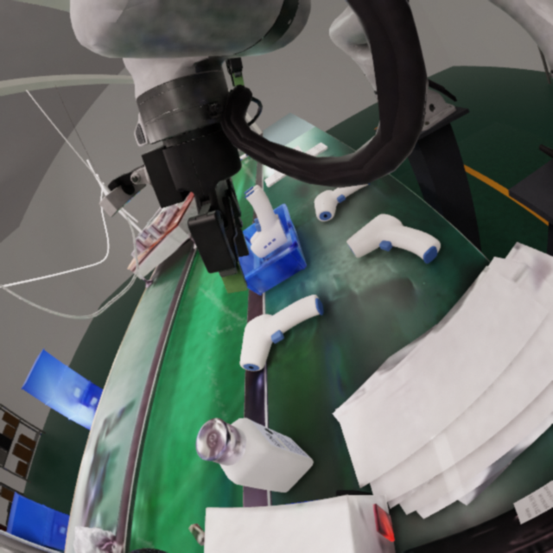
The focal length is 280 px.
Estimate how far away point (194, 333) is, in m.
0.667
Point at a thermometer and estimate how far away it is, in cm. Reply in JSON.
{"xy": [260, 341], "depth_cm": 40.5}
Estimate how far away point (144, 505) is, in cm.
35.3
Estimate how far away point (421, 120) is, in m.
0.087
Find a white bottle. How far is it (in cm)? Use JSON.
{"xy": [266, 469], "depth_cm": 21.2}
